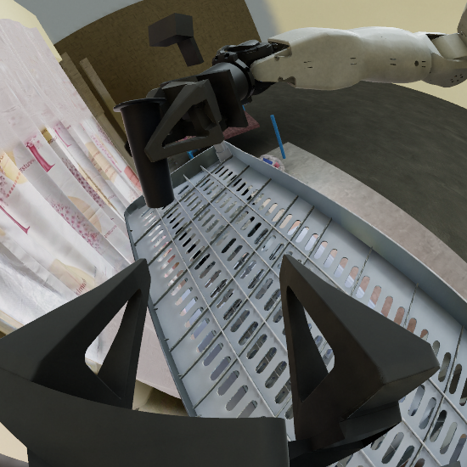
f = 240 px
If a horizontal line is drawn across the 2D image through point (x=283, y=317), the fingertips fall above it.
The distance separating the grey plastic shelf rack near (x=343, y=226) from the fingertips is 234 millimeters.
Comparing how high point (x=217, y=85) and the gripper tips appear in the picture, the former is higher.
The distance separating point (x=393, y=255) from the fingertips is 212 millimeters.
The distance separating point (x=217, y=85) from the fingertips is 189 millimeters.
